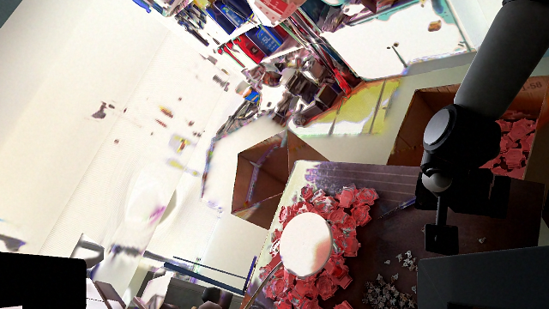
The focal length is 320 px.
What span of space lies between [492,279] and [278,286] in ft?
3.17

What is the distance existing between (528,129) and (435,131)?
3.029ft

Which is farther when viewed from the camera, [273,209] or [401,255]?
[273,209]

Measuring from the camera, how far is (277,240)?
39.61 inches

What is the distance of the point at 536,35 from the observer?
1.053 feet

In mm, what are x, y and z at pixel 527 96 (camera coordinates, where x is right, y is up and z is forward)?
(779, 178, 979)

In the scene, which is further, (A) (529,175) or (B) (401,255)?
(A) (529,175)

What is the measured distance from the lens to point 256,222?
166.9 centimetres

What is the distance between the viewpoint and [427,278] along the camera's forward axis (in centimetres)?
8.0

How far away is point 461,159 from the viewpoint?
0.36 m

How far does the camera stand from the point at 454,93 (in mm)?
1109

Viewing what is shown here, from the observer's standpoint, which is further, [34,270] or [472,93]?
[472,93]

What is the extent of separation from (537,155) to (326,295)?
671 millimetres

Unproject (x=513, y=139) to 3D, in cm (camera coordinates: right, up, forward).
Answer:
(78.6, 4.9, 104.8)

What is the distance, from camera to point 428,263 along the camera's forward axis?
80mm

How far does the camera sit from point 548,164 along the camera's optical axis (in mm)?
918

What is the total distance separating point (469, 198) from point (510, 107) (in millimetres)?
785
